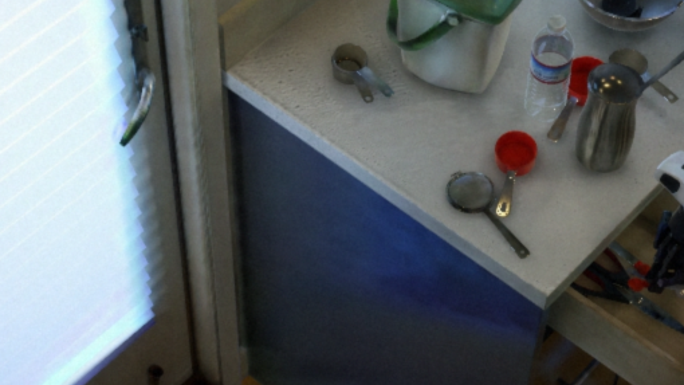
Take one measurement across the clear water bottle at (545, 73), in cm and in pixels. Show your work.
Real size: about 6.2 cm
Edge pixels: (528, 71), (569, 77)
Size in the image = sqrt((569 - 528)^2 + (77 - 71)^2) = 41 px
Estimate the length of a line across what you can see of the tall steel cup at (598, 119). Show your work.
Real size: about 8.2 cm
Edge pixels: (579, 115), (635, 127)
Size in the image = sqrt((635 - 579)^2 + (127 - 115)^2) = 57 px
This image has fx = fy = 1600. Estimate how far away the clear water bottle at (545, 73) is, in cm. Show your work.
Depth = focal length * real size / size in the image = 1600 * 6.2 / 41 = 242.0 cm
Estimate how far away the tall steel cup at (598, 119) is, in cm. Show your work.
Depth = focal length * real size / size in the image = 1600 * 8.2 / 57 = 230.2 cm
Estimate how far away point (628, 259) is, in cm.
245.5
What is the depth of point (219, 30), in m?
2.43
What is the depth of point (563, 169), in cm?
237.8
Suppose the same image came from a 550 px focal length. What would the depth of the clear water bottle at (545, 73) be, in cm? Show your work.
Depth = focal length * real size / size in the image = 550 * 6.2 / 41 = 83.2 cm
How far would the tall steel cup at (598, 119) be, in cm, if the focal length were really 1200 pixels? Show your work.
Depth = focal length * real size / size in the image = 1200 * 8.2 / 57 = 172.6 cm
